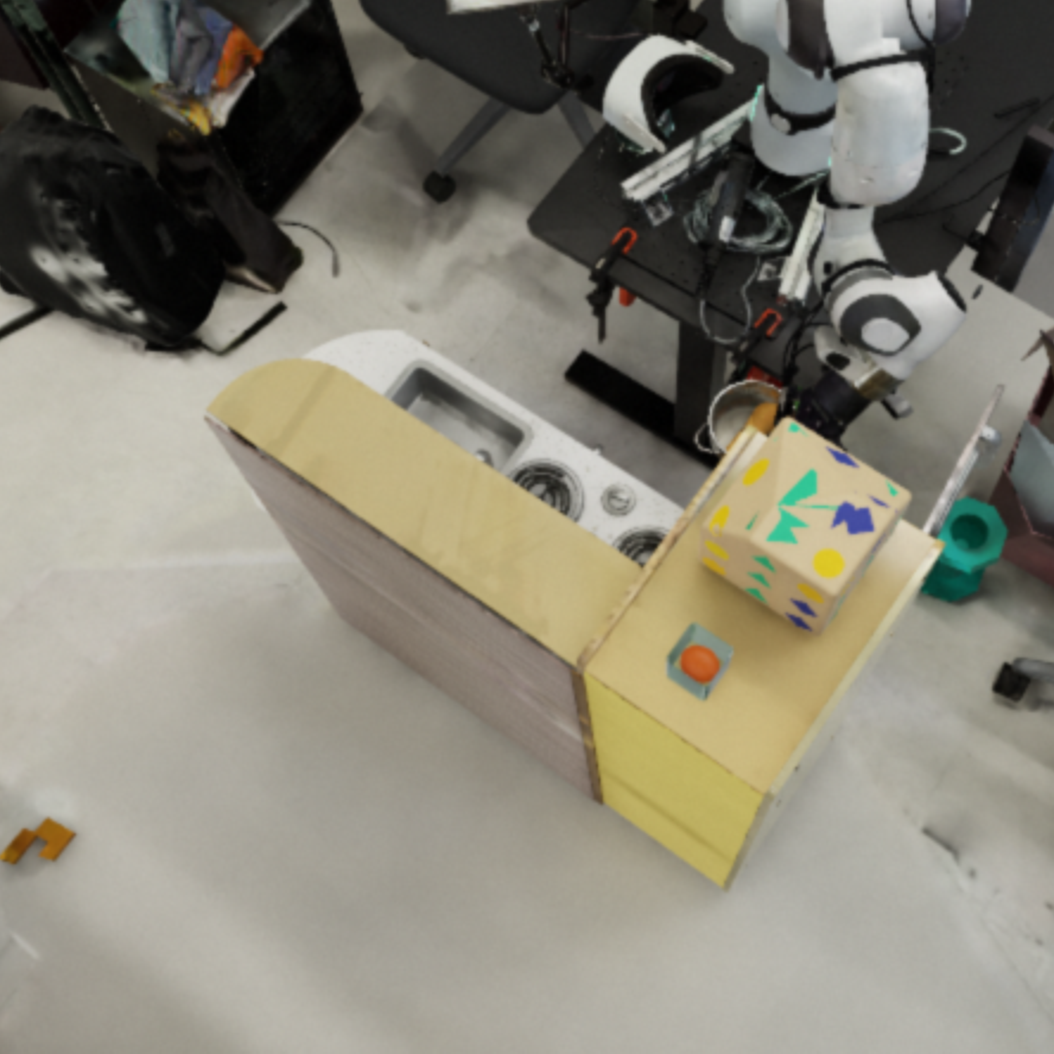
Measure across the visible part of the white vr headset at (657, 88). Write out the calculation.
Actual size ≈ 18.1 cm
Edge pixels: (619, 132), (696, 45)
Apparent size = √((696 - 619)² + (132 - 45)²) = 116 px
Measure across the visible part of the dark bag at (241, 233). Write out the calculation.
Actual size ≈ 35.5 cm
Edge pixels: (156, 174), (294, 271)
Apparent size = √((294 - 156)² + (271 - 174)²) = 169 px
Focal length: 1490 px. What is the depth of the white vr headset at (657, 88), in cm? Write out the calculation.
Depth = focal length × actual size / apparent size = 1490 × 18.1 / 116 = 232.5 cm
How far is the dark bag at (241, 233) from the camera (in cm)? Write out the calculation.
Depth = focal length × actual size / apparent size = 1490 × 35.5 / 169 = 313.0 cm
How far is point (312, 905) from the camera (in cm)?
273.4
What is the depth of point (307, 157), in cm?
329.3
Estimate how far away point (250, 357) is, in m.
3.161
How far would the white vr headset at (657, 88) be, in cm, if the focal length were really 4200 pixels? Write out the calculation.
Depth = focal length × actual size / apparent size = 4200 × 18.1 / 116 = 655.3 cm
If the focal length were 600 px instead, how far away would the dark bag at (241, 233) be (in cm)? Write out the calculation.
Depth = focal length × actual size / apparent size = 600 × 35.5 / 169 = 126.0 cm
